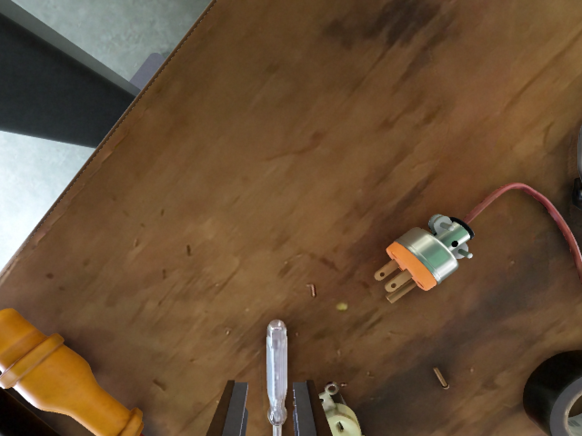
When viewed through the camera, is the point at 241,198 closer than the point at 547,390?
Yes

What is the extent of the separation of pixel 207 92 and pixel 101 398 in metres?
0.209

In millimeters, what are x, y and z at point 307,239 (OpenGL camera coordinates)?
(10, -14, -156)

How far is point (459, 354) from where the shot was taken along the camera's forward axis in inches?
6.95

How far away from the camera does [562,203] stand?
16.4 centimetres

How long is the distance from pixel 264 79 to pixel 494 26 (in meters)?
0.135

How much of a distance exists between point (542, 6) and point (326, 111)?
13.3cm

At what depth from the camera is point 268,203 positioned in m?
0.150

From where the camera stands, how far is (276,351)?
152 millimetres

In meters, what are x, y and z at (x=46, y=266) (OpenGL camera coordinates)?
(-0.163, -0.032, -0.145)

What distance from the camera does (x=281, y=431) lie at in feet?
0.559

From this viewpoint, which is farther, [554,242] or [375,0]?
[554,242]

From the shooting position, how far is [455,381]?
7.08 inches

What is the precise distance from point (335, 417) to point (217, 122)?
20.3 centimetres

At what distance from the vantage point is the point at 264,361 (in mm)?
167

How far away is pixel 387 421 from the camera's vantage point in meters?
0.181

